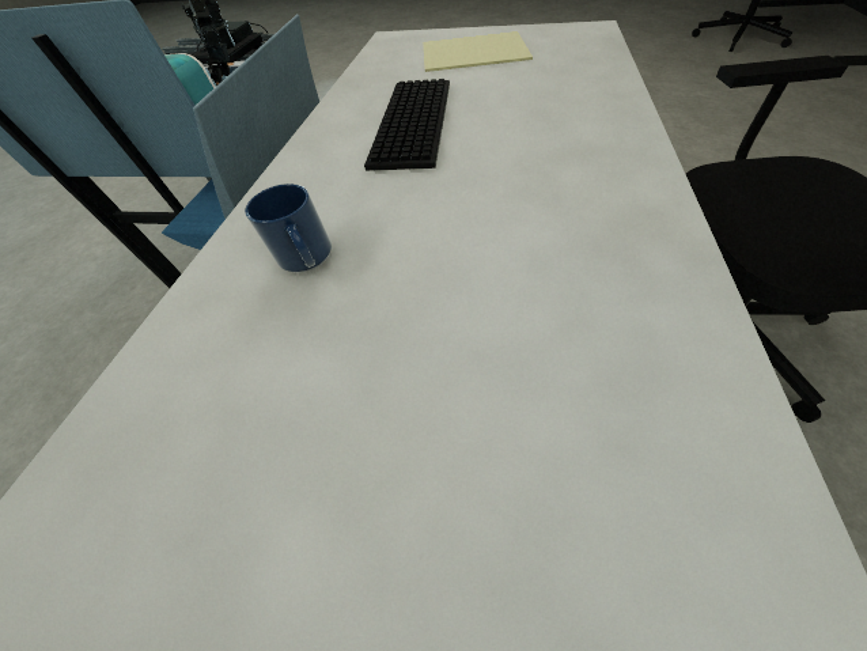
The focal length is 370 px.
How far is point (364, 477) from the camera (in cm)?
34.8
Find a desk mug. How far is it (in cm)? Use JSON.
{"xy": [288, 223], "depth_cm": 46.3}
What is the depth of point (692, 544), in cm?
29.8
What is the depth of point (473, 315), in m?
0.458
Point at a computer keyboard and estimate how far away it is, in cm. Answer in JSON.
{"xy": [417, 142], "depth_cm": 70.0}
